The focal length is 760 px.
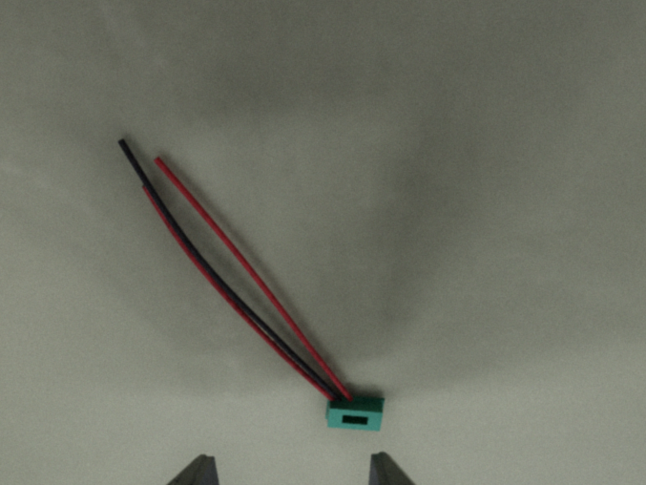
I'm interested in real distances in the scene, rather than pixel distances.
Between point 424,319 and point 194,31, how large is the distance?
0.232 feet

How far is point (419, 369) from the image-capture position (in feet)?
0.524

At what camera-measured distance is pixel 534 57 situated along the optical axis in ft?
0.410

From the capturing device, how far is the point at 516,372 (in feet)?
0.524

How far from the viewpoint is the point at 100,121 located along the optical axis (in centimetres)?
13.2

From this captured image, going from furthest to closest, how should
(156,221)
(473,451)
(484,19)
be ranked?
(473,451)
(156,221)
(484,19)

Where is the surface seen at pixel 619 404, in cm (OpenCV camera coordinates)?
(6.4, 3.5, 16.4)

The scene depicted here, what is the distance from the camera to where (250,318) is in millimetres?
151

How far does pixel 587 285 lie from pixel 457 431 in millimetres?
45

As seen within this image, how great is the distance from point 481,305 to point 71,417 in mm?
93

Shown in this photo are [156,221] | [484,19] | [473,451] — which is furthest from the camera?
[473,451]

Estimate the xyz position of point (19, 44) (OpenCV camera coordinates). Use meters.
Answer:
(-0.050, -0.032, 0.125)

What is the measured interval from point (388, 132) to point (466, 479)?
0.292ft

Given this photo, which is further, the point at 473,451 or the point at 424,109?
the point at 473,451

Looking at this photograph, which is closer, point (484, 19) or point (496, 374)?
point (484, 19)

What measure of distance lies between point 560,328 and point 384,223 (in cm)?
4.4

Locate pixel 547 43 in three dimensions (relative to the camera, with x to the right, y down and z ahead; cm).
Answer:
(3.6, -3.2, 12.4)

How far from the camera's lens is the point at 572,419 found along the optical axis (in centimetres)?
16.6

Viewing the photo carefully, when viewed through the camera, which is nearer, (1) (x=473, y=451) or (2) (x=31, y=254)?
(2) (x=31, y=254)

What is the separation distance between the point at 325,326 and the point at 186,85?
56 millimetres

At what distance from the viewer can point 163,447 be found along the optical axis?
173 millimetres

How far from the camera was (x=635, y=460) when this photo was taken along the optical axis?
17.3 centimetres

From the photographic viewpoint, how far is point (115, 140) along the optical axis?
134mm
